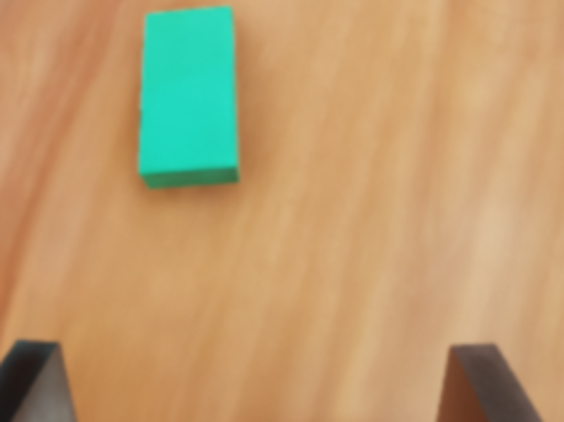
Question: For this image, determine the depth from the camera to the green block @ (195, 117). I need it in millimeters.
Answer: About 174 mm.

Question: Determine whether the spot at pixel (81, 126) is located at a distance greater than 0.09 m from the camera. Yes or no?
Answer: Yes.

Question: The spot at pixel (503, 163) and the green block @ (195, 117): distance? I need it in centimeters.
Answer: About 10.0 cm.

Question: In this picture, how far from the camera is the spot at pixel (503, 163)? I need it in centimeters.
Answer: About 18.4 cm.

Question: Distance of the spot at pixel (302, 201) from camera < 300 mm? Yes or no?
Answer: Yes.

